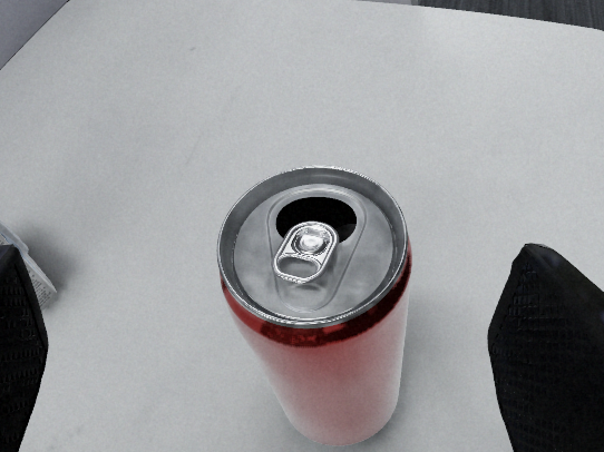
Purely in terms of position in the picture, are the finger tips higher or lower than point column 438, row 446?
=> Higher.
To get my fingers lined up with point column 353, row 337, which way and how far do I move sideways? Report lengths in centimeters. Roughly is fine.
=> 2cm right.
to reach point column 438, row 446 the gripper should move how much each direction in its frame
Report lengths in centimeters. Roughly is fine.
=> 8cm right / 18cm down / 7cm forward.
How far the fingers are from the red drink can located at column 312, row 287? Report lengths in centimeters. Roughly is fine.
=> About 7cm.
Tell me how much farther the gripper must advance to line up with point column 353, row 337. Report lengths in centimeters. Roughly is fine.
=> About 4cm.
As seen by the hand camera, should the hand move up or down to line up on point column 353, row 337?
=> Down.
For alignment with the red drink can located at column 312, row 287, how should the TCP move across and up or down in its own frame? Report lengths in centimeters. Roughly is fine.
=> 1cm right / 4cm down.
